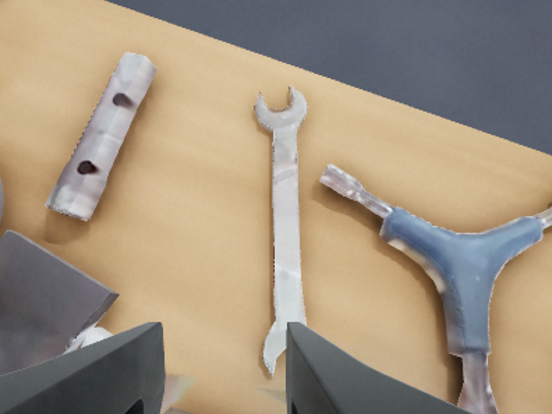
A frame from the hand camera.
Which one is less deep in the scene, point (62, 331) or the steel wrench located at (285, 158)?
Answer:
Point (62, 331) is nearer the lens.
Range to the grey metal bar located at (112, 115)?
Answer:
The depth is 16.9 cm.
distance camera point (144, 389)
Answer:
Around 7.0 cm.
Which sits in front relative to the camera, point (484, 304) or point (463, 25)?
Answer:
Going with point (484, 304).
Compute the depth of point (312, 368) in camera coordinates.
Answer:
It's 4.9 cm away.
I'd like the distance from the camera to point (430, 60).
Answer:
Roughly 47.3 cm.
